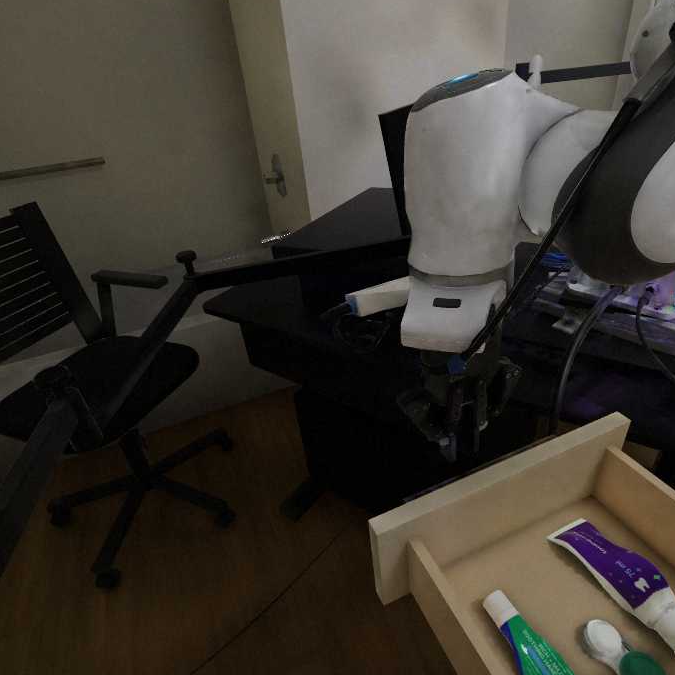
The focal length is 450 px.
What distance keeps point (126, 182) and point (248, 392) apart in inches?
40.65

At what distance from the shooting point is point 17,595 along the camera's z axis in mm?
1220

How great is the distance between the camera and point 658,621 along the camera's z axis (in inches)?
14.29

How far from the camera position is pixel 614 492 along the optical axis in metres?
0.470

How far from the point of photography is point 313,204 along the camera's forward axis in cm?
158.6

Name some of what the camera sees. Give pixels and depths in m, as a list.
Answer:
- cord [671, 376]: 0.551 m
- office chair [93, 370]: 1.254 m
- purple tube [655, 596]: 0.373 m

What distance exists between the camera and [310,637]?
1.038m

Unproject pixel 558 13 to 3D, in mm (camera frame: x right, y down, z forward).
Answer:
(662, -967, 1366)

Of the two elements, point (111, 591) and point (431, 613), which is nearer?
point (431, 613)

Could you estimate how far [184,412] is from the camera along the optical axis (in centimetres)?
176.5

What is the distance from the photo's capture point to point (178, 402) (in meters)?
1.735

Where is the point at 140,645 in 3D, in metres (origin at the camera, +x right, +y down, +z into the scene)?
(-0.474, 0.743, 1.069)

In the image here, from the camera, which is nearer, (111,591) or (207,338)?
(111,591)

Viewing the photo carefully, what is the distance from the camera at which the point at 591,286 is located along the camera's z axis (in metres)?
0.720

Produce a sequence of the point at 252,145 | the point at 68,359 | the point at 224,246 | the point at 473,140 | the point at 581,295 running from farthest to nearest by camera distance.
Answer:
the point at 224,246, the point at 252,145, the point at 68,359, the point at 581,295, the point at 473,140

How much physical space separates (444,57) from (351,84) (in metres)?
0.347

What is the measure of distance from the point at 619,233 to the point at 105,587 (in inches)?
55.40

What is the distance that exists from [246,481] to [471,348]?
1.306m
